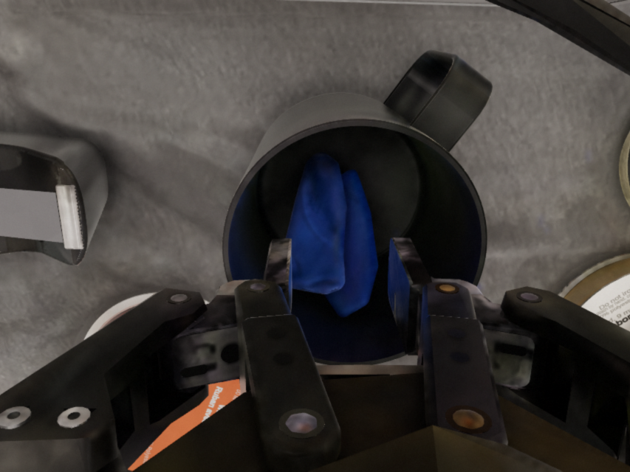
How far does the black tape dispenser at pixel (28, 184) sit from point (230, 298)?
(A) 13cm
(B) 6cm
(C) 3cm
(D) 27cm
(A) 13cm
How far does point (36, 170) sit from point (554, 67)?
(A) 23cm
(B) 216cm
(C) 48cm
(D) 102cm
(A) 23cm
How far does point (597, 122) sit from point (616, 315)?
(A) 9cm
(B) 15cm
(A) 9cm
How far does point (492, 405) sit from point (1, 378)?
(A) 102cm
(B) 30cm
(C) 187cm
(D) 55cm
(B) 30cm
